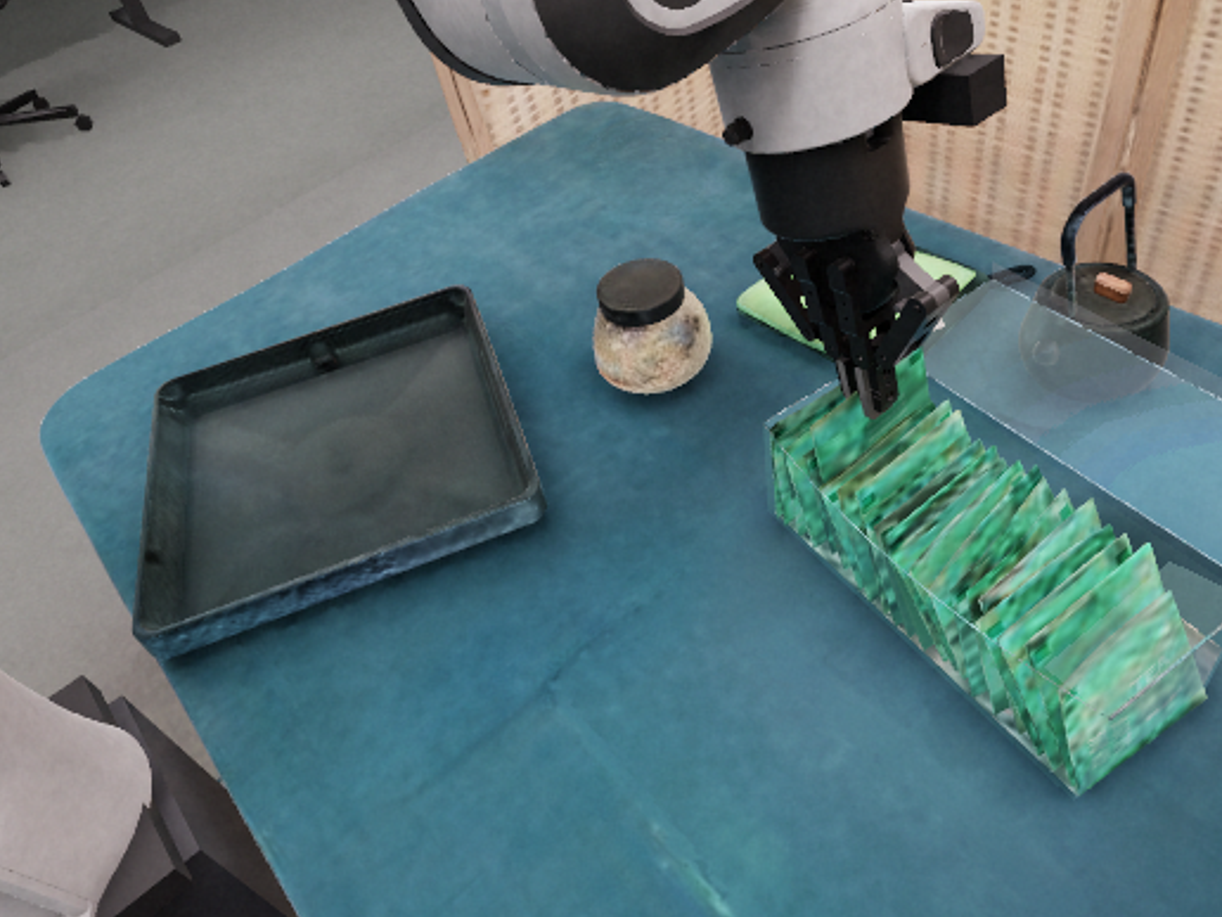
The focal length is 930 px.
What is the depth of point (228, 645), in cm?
62.0
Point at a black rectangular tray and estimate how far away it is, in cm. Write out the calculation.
Location: (332, 486)
Endpoints: (142, 529), (509, 397)
Apparent size = sqrt((509 - 142)**2 + (529 - 397)**2) = 390 px
Real size ~ 28.0 cm
Distance = focal length * real size / apparent size = 930 * 28.0 / 390 = 66.8 cm
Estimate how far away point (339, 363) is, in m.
0.81
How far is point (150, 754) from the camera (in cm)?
57.4
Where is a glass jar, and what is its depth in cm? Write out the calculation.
Location: (633, 354)
Endpoints: (594, 358), (709, 333)
Apparent size = sqrt((709 - 594)**2 + (358 - 333)**2) = 118 px
Real size ~ 8.9 cm
Distance = focal length * real size / apparent size = 930 * 8.9 / 118 = 70.1 cm
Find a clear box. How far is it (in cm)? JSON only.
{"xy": [1204, 486], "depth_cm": 46.8}
